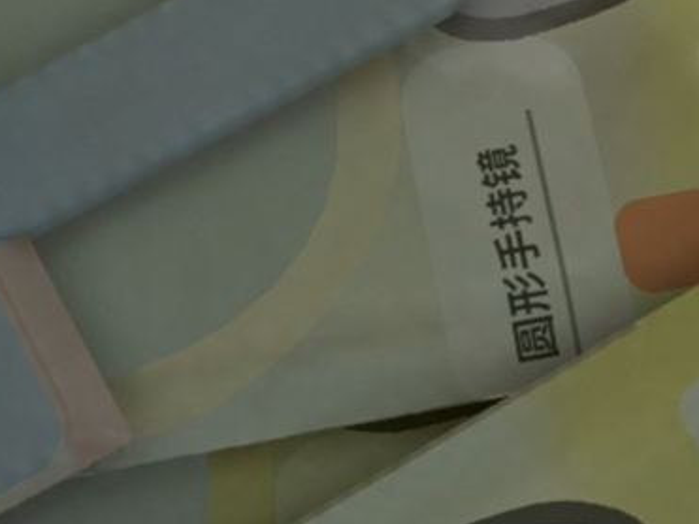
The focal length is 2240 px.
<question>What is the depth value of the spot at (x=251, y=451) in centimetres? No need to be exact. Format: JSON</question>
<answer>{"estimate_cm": 33}</answer>
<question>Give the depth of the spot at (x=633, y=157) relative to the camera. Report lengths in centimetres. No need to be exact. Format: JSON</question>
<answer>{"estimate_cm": 33}</answer>
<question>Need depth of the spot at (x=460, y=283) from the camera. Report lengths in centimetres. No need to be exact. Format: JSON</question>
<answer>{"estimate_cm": 32}</answer>
